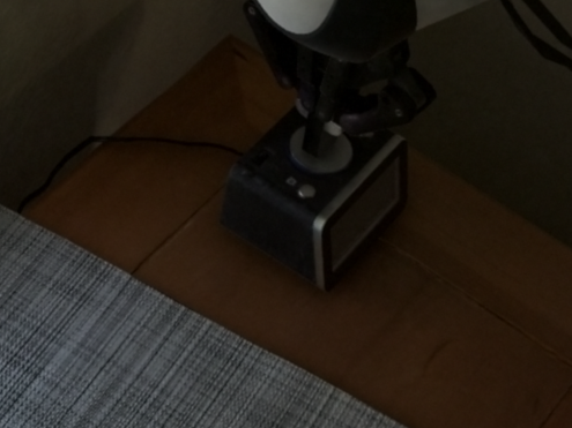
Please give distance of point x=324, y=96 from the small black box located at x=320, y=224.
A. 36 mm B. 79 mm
B.
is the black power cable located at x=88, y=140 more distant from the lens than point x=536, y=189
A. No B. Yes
A.
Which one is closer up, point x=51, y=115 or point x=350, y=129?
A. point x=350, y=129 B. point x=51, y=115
A.
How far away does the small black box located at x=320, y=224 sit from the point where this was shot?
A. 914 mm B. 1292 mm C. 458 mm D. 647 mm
A.
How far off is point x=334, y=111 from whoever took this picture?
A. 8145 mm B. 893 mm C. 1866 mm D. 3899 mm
B.
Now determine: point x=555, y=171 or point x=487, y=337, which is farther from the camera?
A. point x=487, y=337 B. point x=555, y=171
B.
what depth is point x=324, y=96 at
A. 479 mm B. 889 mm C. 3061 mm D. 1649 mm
B.
